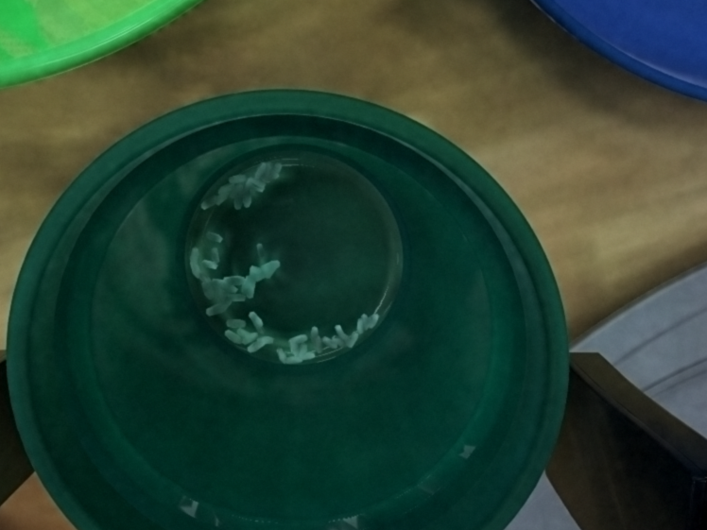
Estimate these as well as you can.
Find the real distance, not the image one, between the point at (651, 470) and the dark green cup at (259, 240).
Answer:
roughly 10.7 cm
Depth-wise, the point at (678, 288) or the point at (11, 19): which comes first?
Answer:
the point at (11, 19)
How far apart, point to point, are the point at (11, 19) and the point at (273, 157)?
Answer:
roughly 6.5 cm
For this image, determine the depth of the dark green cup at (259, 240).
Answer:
roughly 15.9 cm
